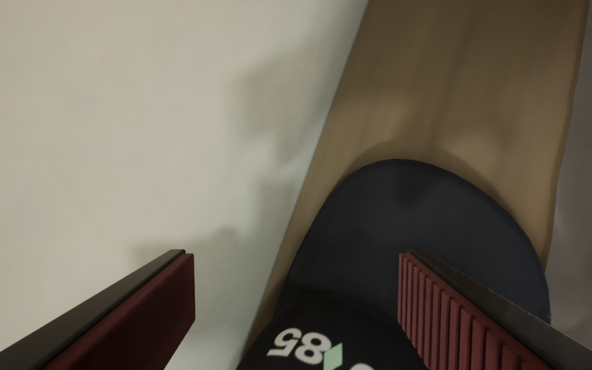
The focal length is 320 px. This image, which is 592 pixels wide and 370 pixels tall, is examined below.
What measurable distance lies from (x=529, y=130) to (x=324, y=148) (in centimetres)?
12.7

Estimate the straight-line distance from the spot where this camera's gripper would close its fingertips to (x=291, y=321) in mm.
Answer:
80

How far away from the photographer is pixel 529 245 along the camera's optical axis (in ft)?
0.492

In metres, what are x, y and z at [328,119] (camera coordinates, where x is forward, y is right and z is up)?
(0.252, 0.025, 0.051)

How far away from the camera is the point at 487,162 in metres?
0.188

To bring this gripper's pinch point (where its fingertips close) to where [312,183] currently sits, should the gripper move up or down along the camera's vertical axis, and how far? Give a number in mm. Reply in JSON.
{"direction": "up", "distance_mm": 32}

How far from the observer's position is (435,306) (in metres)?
0.072

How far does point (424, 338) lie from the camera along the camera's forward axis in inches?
3.08

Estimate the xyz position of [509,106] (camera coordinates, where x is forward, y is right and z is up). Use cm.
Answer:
(18.9, 12.5, 4.6)

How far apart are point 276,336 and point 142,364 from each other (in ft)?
0.374

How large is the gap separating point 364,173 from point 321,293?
0.074m

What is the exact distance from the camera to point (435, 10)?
227 mm

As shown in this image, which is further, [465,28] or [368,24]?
[368,24]

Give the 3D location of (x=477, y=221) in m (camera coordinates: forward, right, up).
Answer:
(0.156, 0.087, -0.017)

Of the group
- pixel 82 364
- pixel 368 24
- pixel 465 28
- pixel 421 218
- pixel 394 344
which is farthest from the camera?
pixel 368 24

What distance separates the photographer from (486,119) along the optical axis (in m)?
0.194

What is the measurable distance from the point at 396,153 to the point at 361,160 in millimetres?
24

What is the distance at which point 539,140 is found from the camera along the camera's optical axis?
177 mm

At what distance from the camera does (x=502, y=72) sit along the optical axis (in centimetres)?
19.5

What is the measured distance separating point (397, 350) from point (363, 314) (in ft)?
0.070

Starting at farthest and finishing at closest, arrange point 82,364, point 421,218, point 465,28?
1. point 465,28
2. point 421,218
3. point 82,364

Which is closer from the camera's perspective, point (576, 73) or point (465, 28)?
point (576, 73)

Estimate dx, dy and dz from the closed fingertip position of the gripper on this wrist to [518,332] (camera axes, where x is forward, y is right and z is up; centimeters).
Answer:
(-5.2, 3.5, 0.8)

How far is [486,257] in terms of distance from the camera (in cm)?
15.1

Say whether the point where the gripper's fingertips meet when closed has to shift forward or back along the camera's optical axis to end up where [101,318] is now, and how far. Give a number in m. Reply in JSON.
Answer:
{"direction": "back", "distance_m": 0.046}

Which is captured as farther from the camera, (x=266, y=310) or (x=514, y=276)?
(x=266, y=310)

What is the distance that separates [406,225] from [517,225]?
1.96 inches
